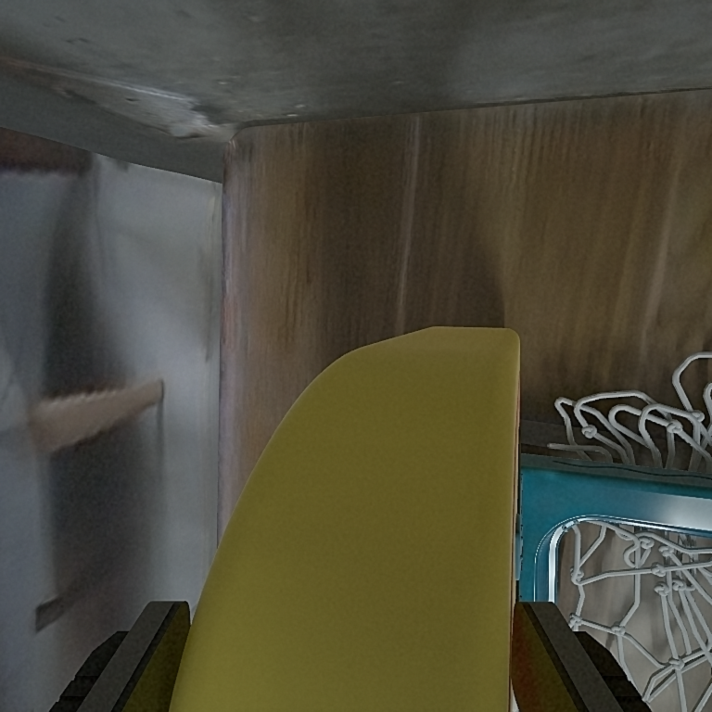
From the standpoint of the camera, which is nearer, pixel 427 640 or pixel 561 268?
pixel 427 640

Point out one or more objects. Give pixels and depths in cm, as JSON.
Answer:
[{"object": "toy basketball hoop", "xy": [349, 571], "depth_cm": 8.4}]

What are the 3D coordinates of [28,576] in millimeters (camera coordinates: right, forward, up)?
(-217, 305, -145)

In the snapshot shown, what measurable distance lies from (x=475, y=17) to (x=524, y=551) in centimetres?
30.0

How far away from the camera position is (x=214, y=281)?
1.464 ft

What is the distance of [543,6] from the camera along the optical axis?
0.725 feet

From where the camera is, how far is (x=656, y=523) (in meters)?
0.256

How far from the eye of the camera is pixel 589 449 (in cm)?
29.2

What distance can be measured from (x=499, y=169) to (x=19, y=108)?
440 millimetres

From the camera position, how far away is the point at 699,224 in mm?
291

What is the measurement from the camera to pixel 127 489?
0.373 meters

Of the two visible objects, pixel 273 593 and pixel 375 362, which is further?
pixel 375 362

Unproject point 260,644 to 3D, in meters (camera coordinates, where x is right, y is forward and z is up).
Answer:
(-0.017, 0.080, -0.050)

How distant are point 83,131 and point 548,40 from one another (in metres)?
0.465

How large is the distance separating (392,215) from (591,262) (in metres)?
0.148

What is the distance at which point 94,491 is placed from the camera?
0.344 m

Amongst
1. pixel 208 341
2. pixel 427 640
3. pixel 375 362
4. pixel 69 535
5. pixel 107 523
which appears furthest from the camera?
pixel 208 341

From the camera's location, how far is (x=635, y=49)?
0.251 meters
